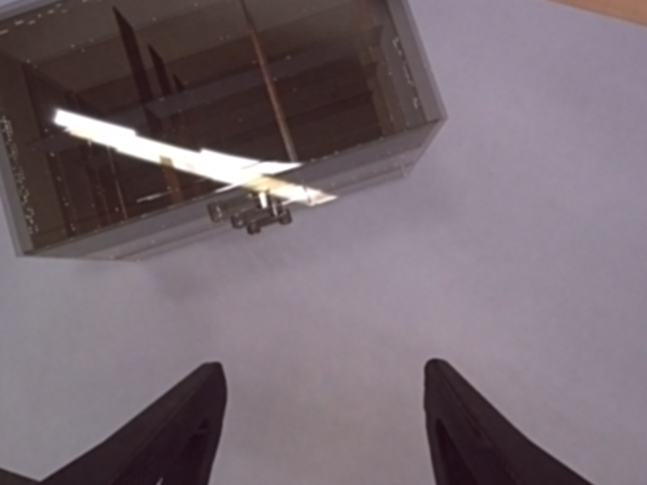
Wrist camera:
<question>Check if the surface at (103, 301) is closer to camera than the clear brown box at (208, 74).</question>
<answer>Nope.</answer>
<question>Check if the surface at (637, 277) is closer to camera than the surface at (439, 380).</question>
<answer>Nope.</answer>
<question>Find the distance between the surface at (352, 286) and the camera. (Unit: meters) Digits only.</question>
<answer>0.266</answer>
